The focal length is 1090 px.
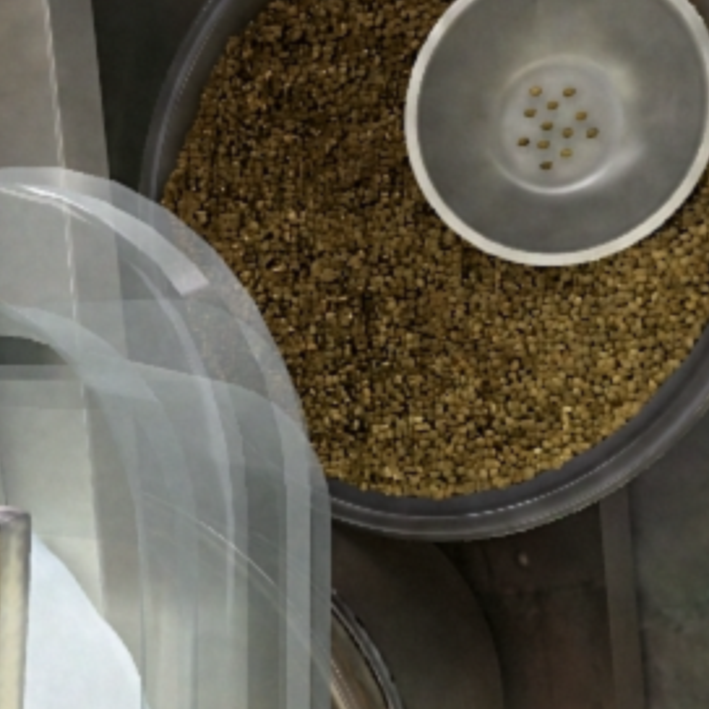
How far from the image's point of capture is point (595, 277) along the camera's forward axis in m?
0.966

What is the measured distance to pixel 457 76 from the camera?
99.5 centimetres

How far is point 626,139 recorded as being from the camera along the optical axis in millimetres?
1002

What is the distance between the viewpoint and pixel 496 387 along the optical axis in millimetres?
954

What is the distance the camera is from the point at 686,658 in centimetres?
117.1

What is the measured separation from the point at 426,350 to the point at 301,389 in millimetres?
118

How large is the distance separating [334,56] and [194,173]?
0.169m

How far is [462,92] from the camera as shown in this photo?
1004 millimetres

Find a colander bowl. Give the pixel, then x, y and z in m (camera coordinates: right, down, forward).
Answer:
(593, 209), at (0.206, -0.124, 0.996)

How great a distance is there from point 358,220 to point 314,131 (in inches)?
3.92

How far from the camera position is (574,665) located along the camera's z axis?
1.071 metres

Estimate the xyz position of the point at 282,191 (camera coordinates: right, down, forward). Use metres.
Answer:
(-0.069, -0.152, 1.041)

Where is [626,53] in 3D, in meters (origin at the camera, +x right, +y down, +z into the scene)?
(0.229, -0.254, 0.988)

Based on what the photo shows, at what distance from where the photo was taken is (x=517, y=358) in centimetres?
95.9
